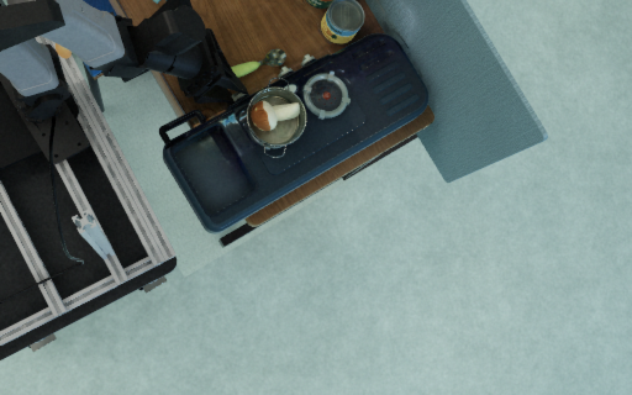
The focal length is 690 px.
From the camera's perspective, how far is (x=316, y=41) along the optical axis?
4.108 ft

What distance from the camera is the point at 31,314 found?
110.1cm

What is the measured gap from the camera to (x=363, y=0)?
1287 millimetres

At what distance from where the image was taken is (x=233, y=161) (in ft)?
3.825

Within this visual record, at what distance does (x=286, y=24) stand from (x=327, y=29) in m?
0.076

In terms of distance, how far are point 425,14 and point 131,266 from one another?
0.644 meters

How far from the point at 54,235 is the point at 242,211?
31.2cm

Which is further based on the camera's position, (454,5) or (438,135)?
(438,135)

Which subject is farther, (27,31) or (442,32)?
(442,32)

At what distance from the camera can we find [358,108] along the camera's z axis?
1.198m

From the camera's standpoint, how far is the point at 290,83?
1.180m

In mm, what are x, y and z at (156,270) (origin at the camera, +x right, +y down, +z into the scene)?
(-270, 124, 1156)

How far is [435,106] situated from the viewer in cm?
127.7

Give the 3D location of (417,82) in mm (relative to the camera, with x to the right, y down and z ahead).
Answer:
(184, -208, 1236)

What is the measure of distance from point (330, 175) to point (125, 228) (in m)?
0.364

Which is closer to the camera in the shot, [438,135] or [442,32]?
[442,32]

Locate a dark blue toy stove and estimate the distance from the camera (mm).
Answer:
(388, 98), 1216 mm

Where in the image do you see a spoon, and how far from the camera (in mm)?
(275, 56), 1223 mm

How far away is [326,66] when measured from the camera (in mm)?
1197
